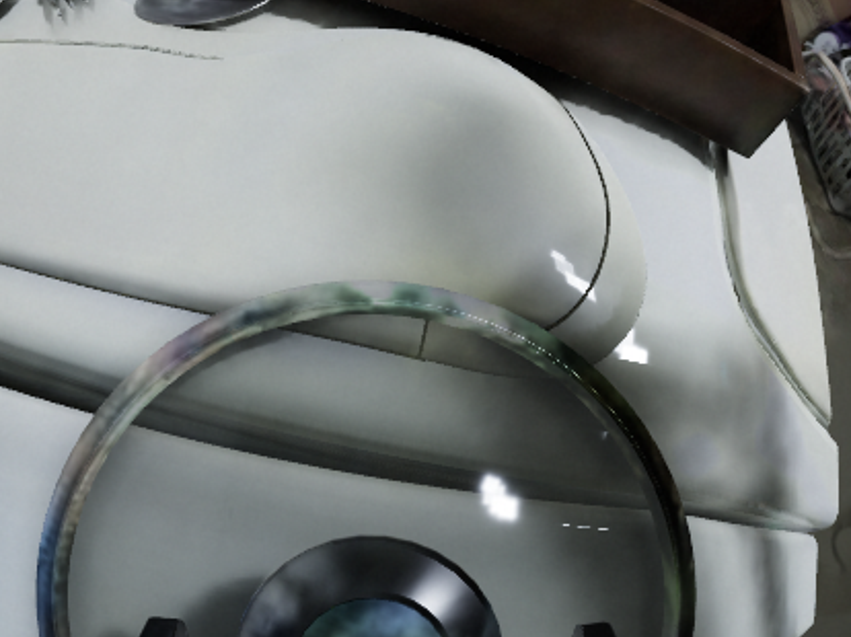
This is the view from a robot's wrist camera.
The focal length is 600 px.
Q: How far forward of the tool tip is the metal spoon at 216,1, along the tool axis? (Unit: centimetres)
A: Approximately 17.4cm.
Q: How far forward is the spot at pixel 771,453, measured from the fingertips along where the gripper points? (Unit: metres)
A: Around 0.090m forward.
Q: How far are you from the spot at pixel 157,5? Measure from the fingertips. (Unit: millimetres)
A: That's about 260mm.
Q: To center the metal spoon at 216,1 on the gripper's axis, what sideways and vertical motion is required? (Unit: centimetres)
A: Move the gripper 7.8cm left and 16.8cm up.
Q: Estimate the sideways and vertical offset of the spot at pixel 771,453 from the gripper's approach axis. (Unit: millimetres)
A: Move 155mm right and 16mm down.
